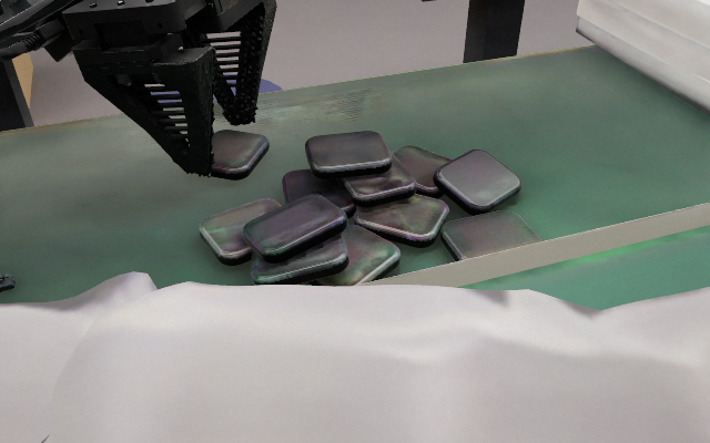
- Please tell me the depth of the dark case at (365, 158) as seen from the camera. Reply in plain English.
- 355mm from the camera.
- Straight-line distance, the spot at (242, 146) to the dark case at (365, 158)? Reply in plain English.
- ~87mm
- What depth would a depth sensor at the camera report for the spot at (677, 369)? Reply in plain English.
- Approximately 170mm.
- Of the spot at (621, 337) and the spot at (54, 7), which is a longer way from the camera? Reply in plain English.
- The spot at (54, 7) lies farther out.
- Has the spot at (242, 146) got more than 520mm of space between it and the camera?
- No
- In terms of depth, which comes first from the camera: the spot at (254, 423) or the spot at (254, 272)? Reply in plain English.
- The spot at (254, 423) sits closer.
- What's the depth of the spot at (320, 339) in this frame? Reply in plain English.
- The spot at (320, 339) sits about 172mm away.
- How much is the distance from the spot at (677, 369) to the spot at (254, 272)? Reply in plain English.
- I get 182mm.
